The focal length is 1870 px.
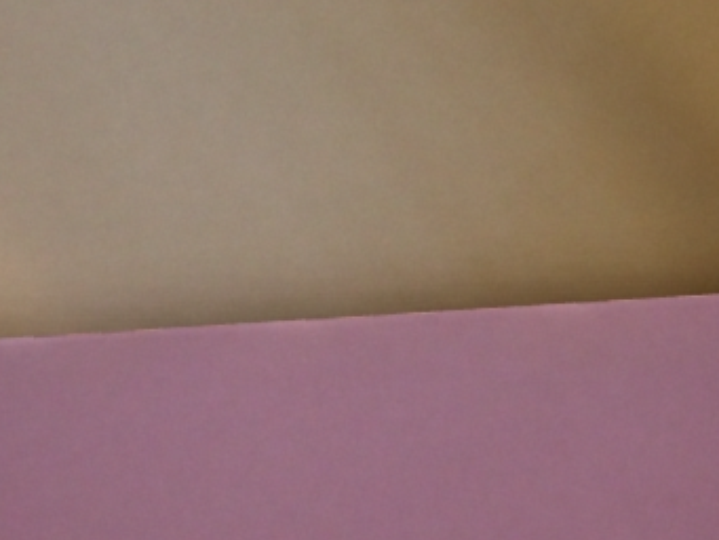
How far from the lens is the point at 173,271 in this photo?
12.9cm

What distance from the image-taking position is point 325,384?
11.3 cm

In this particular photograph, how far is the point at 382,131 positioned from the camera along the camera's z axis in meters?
0.13

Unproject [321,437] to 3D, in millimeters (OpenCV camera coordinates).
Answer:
(-2, 10, 112)

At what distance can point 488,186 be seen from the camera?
12.8 cm

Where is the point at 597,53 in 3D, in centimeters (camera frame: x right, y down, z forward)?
(1.7, -1.5, 12.9)

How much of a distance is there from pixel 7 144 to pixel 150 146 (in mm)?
10

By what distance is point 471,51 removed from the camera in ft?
0.43

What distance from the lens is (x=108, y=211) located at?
0.429 feet

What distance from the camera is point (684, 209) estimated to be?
0.412 ft

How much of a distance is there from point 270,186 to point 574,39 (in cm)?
2.4

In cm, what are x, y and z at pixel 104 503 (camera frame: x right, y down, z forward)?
(-1.5, 1.4, 11.3)

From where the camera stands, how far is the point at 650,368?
111 mm

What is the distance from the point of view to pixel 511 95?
129 mm
